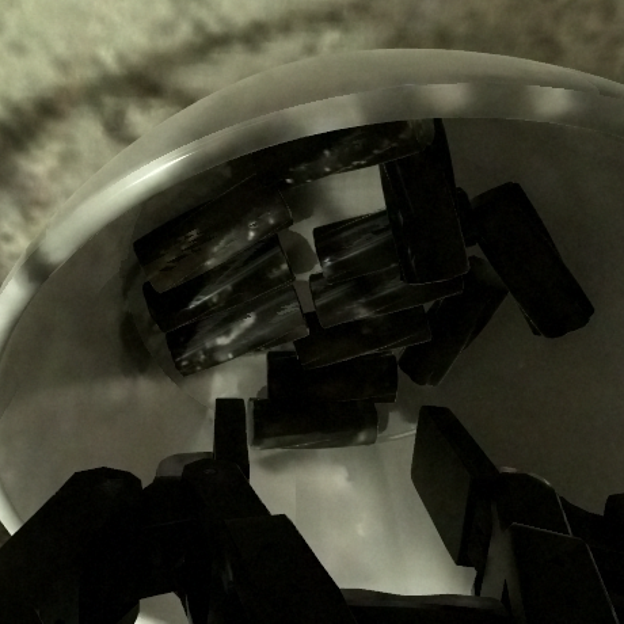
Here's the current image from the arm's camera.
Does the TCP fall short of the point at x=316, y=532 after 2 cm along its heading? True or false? false
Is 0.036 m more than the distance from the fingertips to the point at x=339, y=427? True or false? true
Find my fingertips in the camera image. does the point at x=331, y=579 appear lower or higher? Lower.
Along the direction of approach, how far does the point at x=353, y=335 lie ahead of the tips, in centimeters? 1.2 cm.
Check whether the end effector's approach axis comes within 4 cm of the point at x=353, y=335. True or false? true
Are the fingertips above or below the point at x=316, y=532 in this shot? Above.
